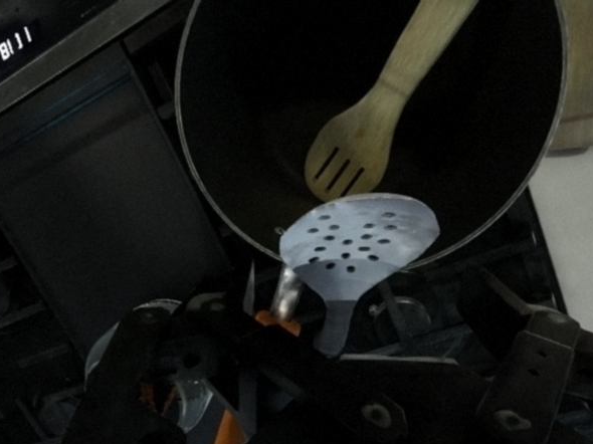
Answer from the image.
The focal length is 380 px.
Sideways move to line up with the wooden utensil at (376, 126), please.
=> Right by 32 mm.
Lateral offset direction of pixel (161, 10) relative to the TCP: left or right?
=> Left.
what sideways move puts the gripper in line with pixel (557, 246)?
=> Right by 220 mm.
in gripper-cam coordinates, is the wooden utensil at (376, 126) an up move or a down move?
=> Up.
How much further along its pointing direction must the tool tip go to reach the level of pixel (161, 10)?
=> 235 mm.
